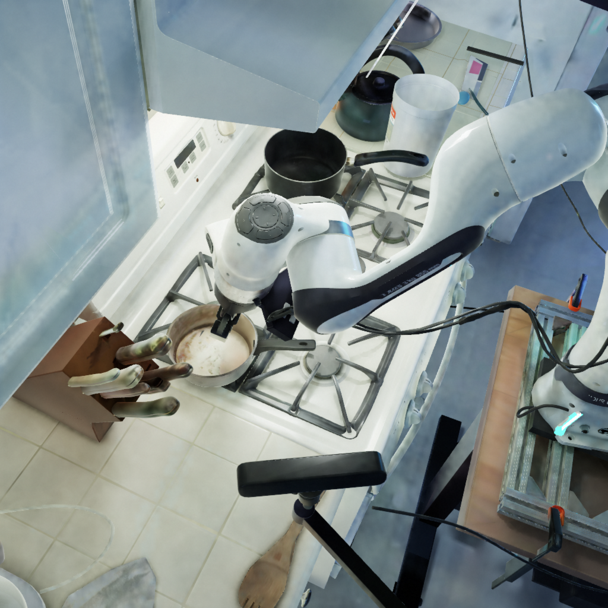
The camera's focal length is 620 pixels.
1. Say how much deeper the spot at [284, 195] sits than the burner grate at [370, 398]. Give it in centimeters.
around 23.1 centimeters
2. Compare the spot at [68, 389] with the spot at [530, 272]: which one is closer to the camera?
the spot at [68, 389]
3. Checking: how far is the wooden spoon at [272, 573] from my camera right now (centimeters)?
around 94.5 centimeters
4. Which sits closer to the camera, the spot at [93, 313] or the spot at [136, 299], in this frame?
the spot at [93, 313]
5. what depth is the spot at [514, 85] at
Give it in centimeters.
around 178.7 centimeters
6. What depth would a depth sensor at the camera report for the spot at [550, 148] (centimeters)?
around 67.1 centimeters
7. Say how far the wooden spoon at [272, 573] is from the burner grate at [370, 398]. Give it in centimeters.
around 34.8 centimeters
